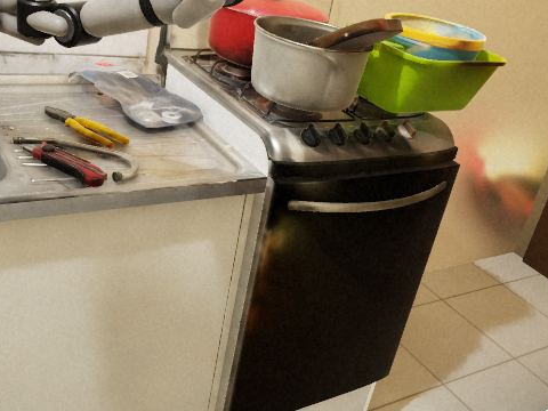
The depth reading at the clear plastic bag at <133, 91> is 1.40 m.
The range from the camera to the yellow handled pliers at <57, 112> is 1.26 m.
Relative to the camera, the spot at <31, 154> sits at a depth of 1.11 m.
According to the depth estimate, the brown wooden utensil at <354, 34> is 1.12 m from the camera.
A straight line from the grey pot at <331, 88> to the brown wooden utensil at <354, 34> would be 0.12 m long.
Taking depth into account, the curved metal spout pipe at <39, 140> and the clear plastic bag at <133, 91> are 0.31 m apart.
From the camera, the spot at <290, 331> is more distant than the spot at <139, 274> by 0.23 m.
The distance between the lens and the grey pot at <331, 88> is 1.20 m.
